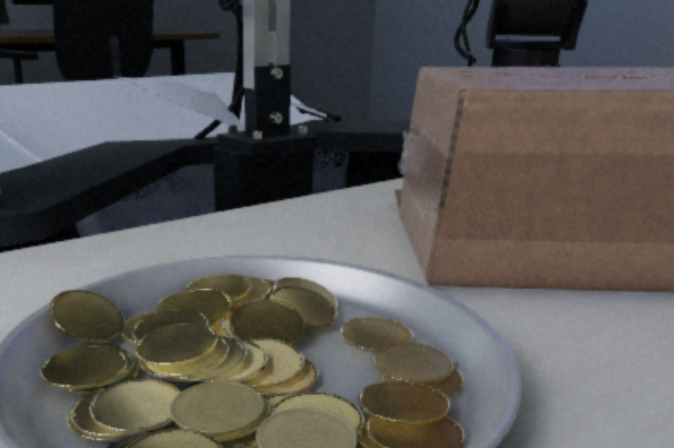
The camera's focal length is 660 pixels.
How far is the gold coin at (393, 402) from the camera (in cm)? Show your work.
Real size ≈ 3.4 cm
Opposite edges: (358, 402), (449, 402)
Apparent size = 449 − 358 = 91 px
Depth = focal length × real size / apparent size = 660 × 3.4 / 91 = 24.7 cm
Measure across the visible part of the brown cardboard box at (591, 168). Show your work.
Real size ≈ 12.9 cm
Opposite edges: (591, 68), (591, 289)
Apparent size = 289 − 68 = 221 px
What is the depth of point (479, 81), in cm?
35.1
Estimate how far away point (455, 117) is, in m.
0.323
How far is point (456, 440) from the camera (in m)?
0.221
